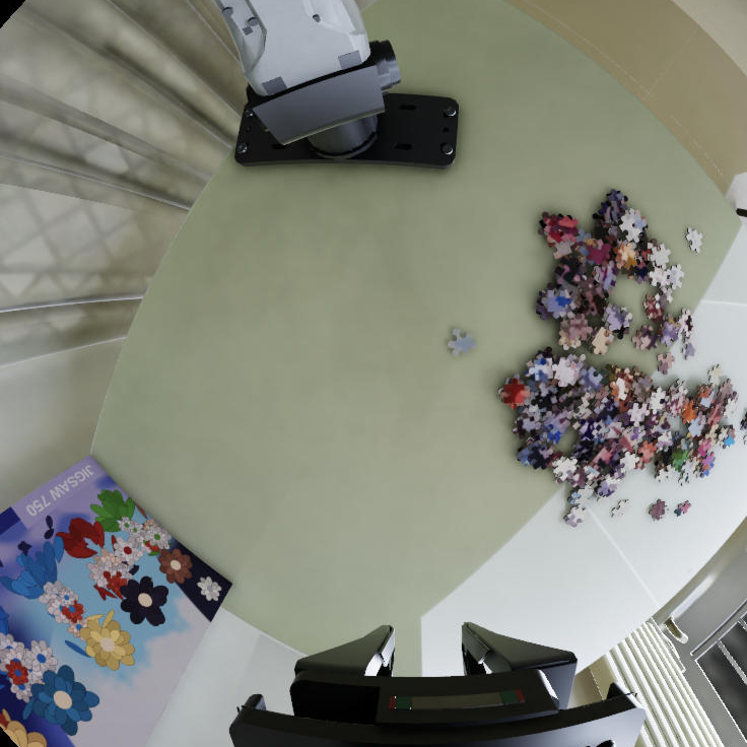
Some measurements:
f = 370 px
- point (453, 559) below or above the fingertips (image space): Above.
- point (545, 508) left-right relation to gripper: Right.
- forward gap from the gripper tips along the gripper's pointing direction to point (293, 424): 7.1 inches.
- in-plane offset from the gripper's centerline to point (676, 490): Right 12.2 inches / up 0.6 inches.
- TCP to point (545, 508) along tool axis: 8.4 inches.
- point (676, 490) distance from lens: 14.2 inches.
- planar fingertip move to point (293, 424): Left 4.8 inches / up 4.1 inches.
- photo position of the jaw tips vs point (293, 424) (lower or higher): Lower.
